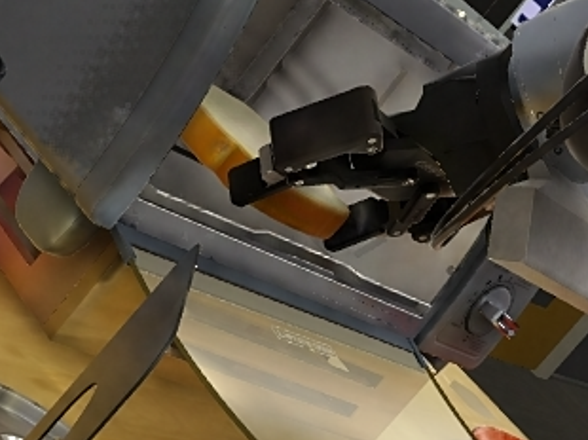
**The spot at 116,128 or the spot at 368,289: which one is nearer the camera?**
the spot at 116,128

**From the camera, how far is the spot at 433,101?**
33.2 inches

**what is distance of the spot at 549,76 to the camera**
31.4 inches

